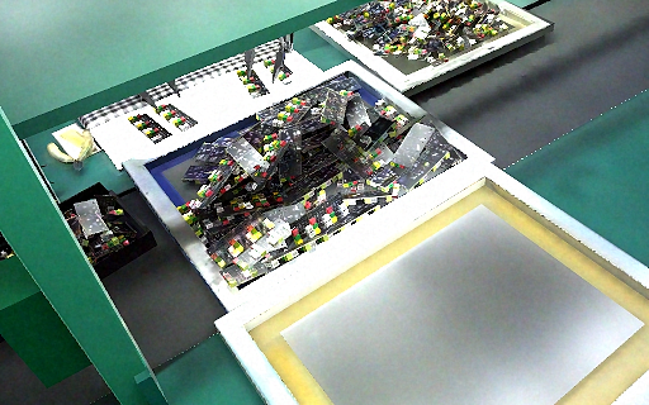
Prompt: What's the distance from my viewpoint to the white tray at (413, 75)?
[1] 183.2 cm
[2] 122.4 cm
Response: 2

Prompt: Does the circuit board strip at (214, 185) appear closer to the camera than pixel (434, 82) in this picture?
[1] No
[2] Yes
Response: 2

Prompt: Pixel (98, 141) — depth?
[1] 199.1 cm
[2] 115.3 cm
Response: 2

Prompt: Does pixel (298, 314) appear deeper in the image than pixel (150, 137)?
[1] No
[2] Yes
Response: 1

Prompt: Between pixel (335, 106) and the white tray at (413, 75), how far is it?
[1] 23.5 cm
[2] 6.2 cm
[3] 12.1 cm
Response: 1

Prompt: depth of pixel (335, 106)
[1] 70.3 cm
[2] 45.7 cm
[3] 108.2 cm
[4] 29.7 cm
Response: 3

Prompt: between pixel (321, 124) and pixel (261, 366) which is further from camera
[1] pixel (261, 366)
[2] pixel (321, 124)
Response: 2

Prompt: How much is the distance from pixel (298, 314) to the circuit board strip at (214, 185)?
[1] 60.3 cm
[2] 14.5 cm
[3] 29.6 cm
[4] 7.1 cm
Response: 3

